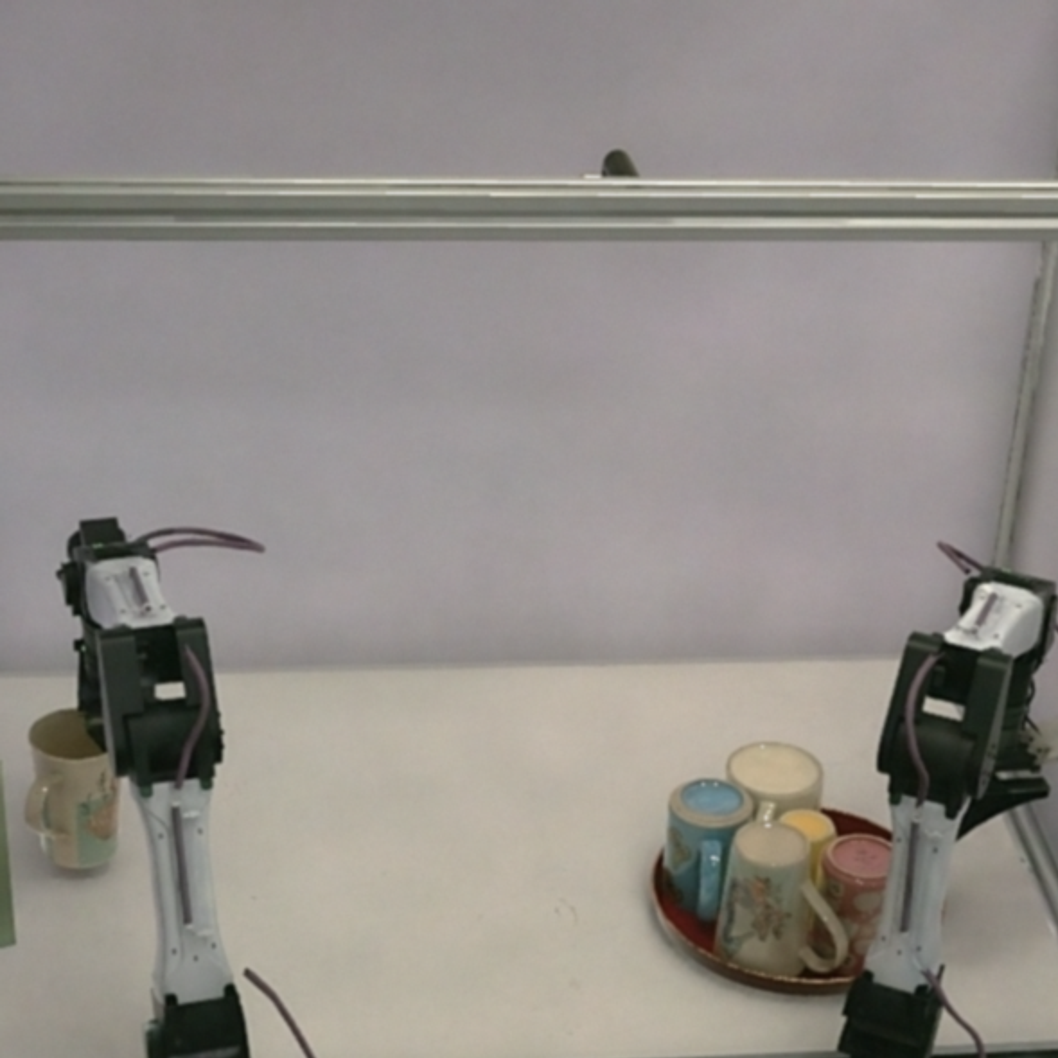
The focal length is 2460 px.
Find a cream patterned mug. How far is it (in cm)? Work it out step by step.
Location: (760, 915)
Edges: (724, 889), (829, 907)
Size in pixels = sqrt((829 - 724)^2 + (907 - 889)^2) = 107 px
Actual size: about 10.4 cm
Distance from the camera = focal length * actual size / size in pixels = 2460 * 10.4 / 107 = 239.1 cm
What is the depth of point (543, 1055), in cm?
231.6
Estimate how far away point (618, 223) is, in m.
1.464
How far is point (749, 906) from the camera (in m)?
2.381
